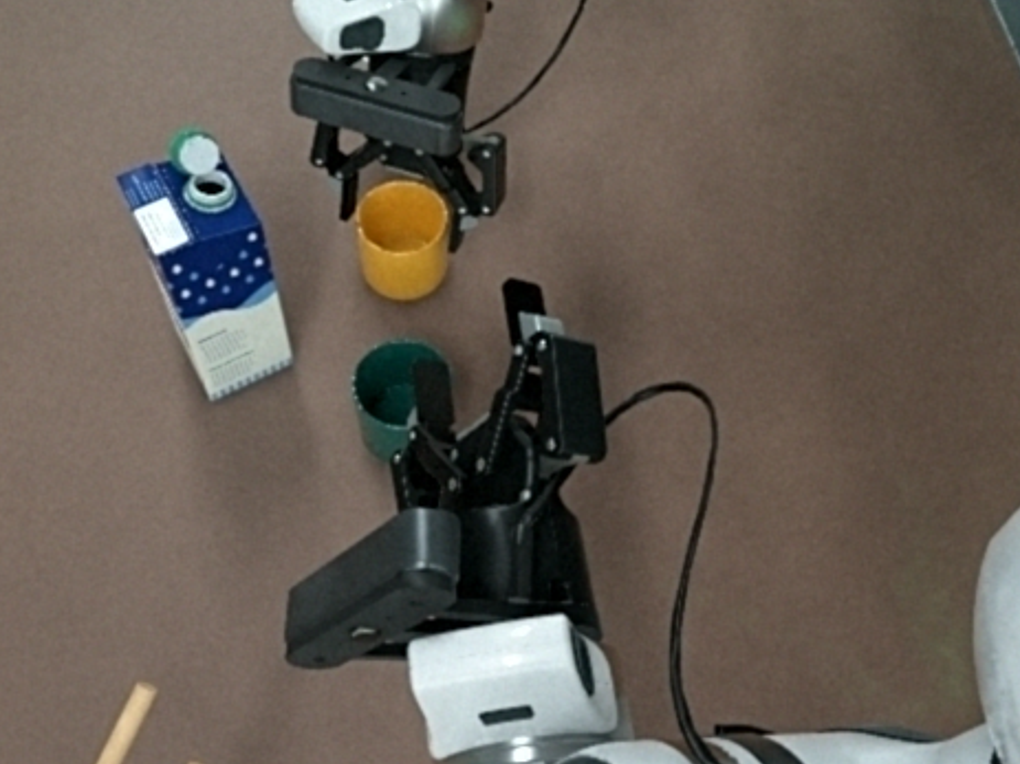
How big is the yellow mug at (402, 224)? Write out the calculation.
Actual size ≈ 9.6 cm
Edges: (402, 180), (402, 298)
Apparent size = 298 - 180 = 118 px
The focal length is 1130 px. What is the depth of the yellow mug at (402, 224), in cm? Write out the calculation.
Distance from the camera = focal length * actual size / apparent size = 1130 * 9.6 / 118 = 91.9 cm
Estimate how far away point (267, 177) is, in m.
1.006
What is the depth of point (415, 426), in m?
0.605
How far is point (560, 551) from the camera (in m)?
0.505
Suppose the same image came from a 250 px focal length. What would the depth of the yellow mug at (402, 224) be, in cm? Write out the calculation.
Distance from the camera = focal length * actual size / apparent size = 250 * 9.6 / 118 = 20.3 cm
